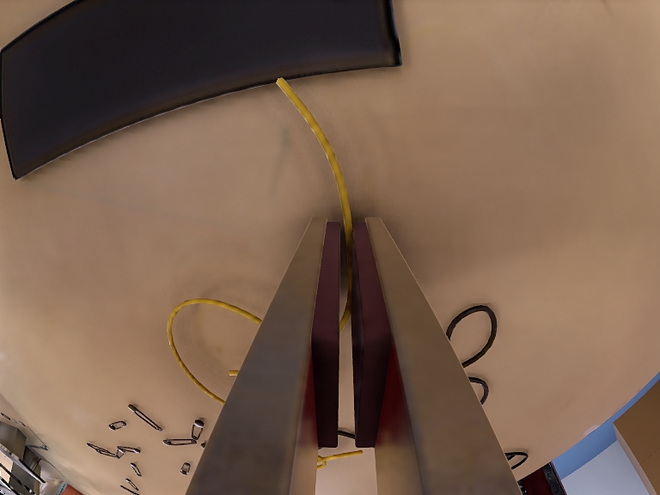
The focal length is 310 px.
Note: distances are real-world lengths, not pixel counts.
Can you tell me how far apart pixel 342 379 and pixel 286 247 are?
0.049 metres

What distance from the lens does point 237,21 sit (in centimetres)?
5.5

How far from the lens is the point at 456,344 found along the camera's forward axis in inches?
3.59

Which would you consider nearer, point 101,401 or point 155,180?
point 155,180

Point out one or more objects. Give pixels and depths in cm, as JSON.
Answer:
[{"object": "yellow cord", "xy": [339, 186], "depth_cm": 6.2}, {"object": "loose black string", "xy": [460, 319], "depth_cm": 8.5}]

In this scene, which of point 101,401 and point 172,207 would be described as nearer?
point 172,207

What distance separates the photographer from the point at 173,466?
13.2 centimetres

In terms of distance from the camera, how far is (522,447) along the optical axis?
119 millimetres

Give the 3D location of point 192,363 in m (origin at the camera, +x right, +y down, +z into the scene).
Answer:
(-0.048, 0.040, 0.097)

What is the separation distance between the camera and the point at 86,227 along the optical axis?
0.079 meters

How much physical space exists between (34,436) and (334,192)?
33.6 cm

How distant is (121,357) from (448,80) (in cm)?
14.1

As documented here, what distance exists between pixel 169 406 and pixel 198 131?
10.9cm

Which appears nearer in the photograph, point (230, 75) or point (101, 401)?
point (230, 75)

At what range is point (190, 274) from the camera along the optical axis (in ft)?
0.276

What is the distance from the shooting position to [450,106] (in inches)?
2.58

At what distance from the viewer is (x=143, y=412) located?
0.369 ft

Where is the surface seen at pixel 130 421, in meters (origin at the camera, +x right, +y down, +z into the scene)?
(-0.099, 0.086, 0.117)
